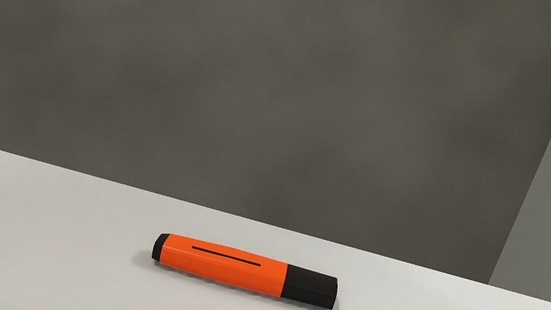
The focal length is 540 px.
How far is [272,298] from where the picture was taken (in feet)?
1.081

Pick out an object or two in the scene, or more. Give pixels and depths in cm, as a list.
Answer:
- orange highlighter [318,289]: 32.4 cm

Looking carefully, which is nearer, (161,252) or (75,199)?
(161,252)

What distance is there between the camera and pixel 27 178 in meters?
0.410

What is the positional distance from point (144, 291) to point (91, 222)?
0.088 metres

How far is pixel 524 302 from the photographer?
41.2 centimetres

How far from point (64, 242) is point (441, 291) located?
0.878 feet

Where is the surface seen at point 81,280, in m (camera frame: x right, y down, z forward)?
(-0.111, 0.072, 0.298)

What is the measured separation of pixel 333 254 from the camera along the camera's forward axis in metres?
0.413

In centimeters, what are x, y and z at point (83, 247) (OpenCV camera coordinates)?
(-12.3, 5.9, 33.3)

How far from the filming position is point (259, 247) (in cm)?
39.2

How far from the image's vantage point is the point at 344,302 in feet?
1.139

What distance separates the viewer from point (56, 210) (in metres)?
0.371

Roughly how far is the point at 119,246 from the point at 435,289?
0.229 metres

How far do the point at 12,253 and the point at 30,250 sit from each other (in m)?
0.011

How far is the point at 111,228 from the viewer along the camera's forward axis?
0.365 m

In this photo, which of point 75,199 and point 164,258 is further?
point 75,199

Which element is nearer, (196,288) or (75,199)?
(196,288)
